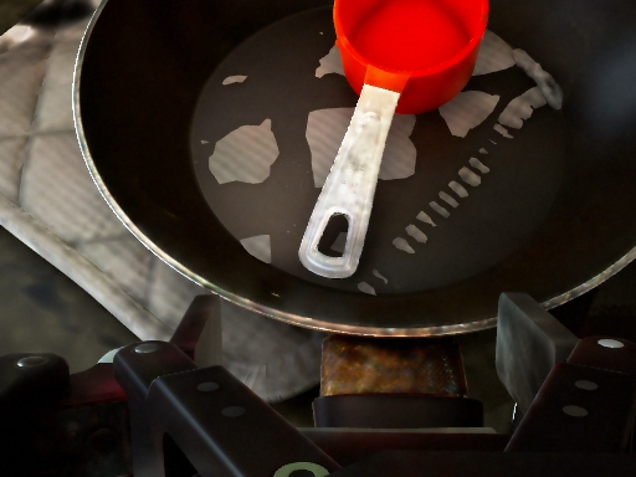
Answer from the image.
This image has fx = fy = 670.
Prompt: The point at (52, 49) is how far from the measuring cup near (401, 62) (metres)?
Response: approximately 0.145 meters

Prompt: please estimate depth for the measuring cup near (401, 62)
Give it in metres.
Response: approximately 0.259 meters

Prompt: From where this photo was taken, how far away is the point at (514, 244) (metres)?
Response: approximately 0.225 meters

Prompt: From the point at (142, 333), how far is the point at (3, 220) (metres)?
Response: approximately 0.070 meters

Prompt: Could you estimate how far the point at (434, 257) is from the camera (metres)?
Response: approximately 0.223 meters

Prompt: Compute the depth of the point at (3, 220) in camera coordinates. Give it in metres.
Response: approximately 0.236 meters

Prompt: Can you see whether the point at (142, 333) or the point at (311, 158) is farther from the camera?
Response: the point at (311, 158)

